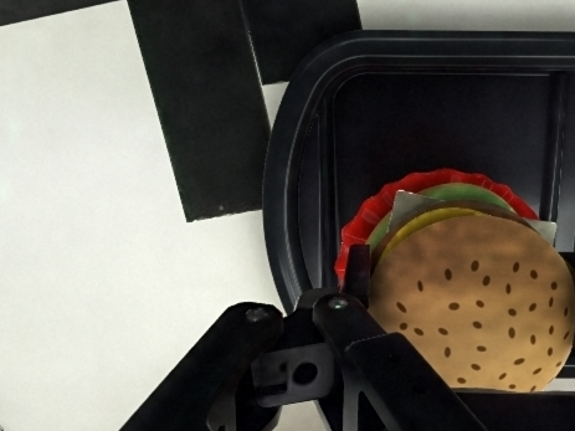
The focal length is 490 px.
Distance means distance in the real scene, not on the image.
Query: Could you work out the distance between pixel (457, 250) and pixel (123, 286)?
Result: 189 mm
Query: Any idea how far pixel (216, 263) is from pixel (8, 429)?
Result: 150 mm
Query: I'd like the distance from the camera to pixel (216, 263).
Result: 258 mm
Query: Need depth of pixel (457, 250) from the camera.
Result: 131 mm
